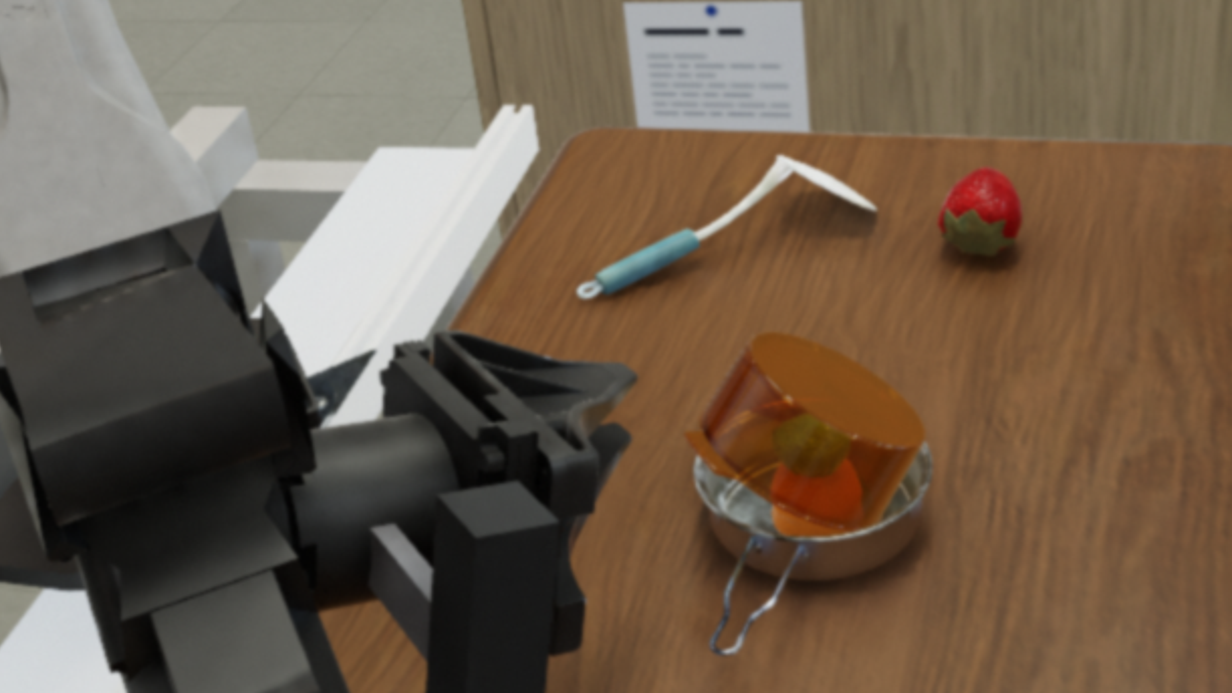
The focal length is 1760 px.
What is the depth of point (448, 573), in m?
0.48
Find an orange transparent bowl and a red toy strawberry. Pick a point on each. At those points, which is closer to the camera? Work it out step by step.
Orange transparent bowl: at (861, 428), depth ~ 68.2 cm
Red toy strawberry: at (968, 210), depth ~ 87.1 cm
Depths: 68.2 < 87.1
Closer to the camera: orange transparent bowl
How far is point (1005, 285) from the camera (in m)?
0.87
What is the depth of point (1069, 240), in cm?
89.2
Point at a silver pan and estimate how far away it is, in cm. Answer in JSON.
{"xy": [732, 524], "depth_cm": 70.2}
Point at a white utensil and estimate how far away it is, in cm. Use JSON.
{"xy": [670, 254], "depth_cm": 91.4}
